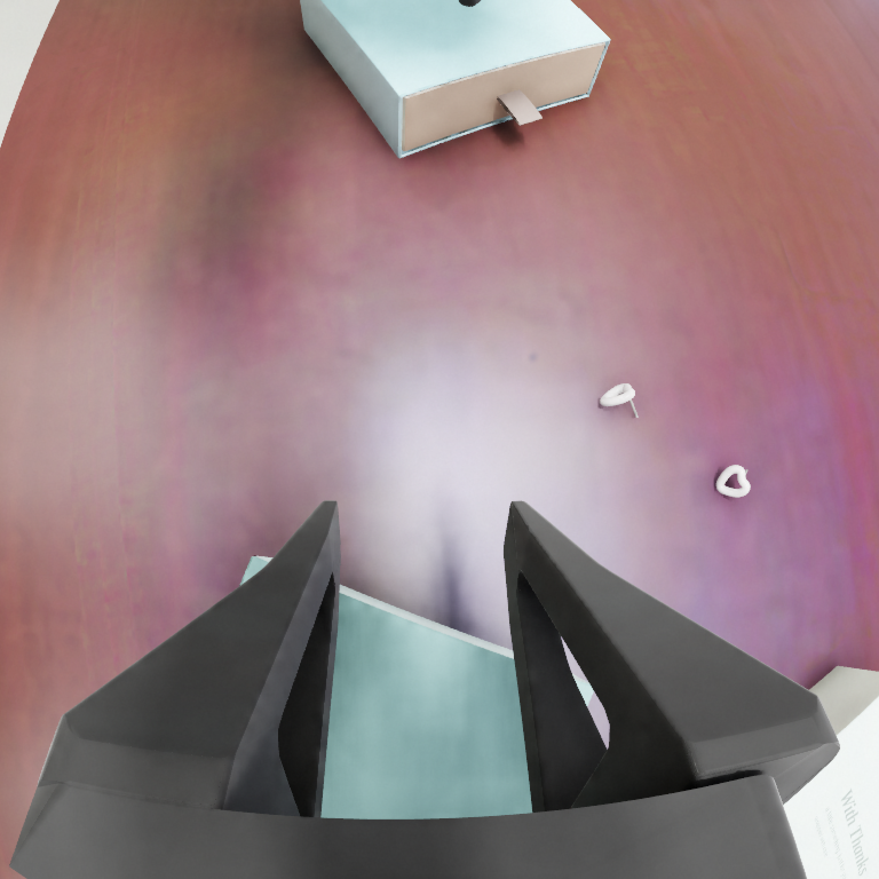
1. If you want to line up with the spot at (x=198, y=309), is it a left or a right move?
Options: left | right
left
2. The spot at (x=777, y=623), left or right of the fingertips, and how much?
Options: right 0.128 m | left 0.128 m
right 0.128 m
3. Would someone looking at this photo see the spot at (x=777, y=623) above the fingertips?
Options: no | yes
no
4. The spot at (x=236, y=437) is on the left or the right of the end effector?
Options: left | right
left
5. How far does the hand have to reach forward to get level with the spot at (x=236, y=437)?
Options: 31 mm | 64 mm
64 mm
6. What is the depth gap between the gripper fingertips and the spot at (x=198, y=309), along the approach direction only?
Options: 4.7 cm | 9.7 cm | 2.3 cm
9.7 cm
